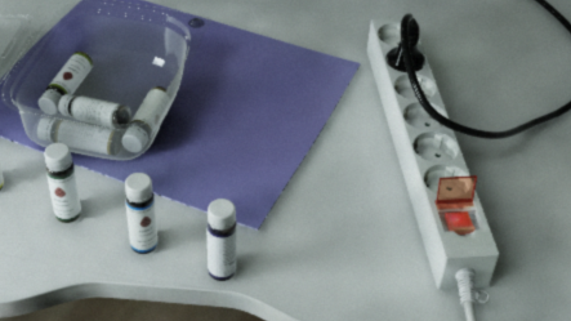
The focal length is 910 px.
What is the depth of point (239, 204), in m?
0.813
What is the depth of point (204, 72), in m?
0.948
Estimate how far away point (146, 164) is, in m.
0.851
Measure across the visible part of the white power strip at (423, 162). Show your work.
Physical size ≈ 5.7 cm
Endpoints: (402, 169), (461, 151)
Size in the image = sqrt((461 - 402)^2 + (169 - 151)^2) = 62 px
